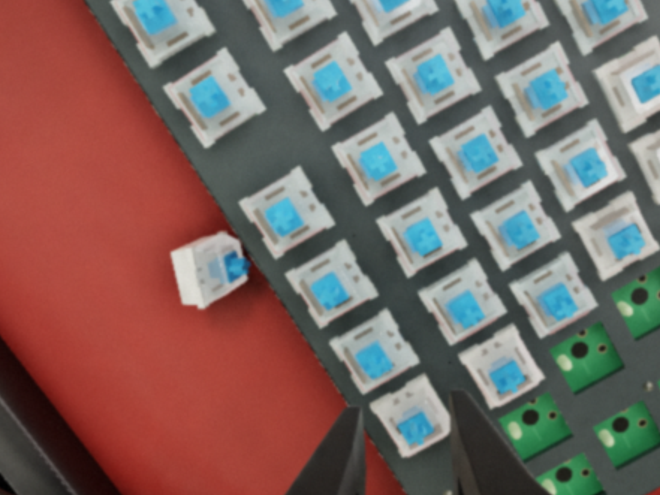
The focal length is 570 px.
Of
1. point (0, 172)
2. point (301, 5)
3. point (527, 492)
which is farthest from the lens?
point (0, 172)

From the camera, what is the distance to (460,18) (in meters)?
0.116

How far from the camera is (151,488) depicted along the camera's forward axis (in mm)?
175

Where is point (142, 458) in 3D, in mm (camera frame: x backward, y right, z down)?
(-173, -51, 59)

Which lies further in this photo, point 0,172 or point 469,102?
point 0,172

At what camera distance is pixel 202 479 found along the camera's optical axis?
0.567ft

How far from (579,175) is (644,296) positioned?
4.0cm

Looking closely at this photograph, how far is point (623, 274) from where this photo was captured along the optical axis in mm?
127

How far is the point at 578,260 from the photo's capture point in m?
0.127

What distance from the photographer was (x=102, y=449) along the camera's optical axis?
0.173 metres

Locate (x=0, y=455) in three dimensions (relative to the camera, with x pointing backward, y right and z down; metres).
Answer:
(-0.165, -0.084, 0.053)

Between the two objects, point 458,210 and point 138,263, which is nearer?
point 458,210

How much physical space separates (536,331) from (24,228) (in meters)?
0.132

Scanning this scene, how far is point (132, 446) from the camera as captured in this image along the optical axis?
0.565 ft

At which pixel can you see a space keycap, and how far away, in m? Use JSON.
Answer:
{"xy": [71, 483], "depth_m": 0.166}

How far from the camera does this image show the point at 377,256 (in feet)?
0.426

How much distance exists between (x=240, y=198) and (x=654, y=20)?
0.323 ft

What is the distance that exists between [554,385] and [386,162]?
68mm
